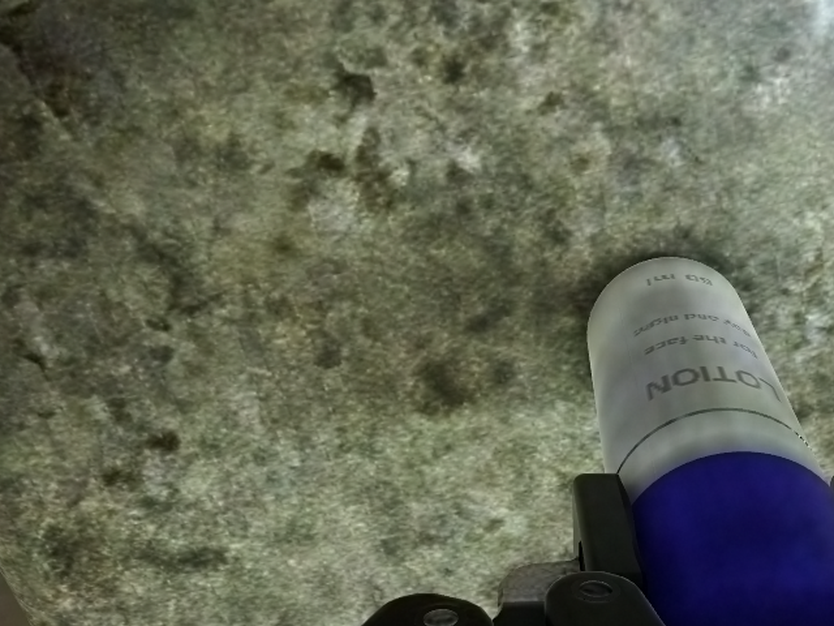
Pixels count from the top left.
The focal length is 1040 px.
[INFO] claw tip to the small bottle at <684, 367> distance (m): 0.028
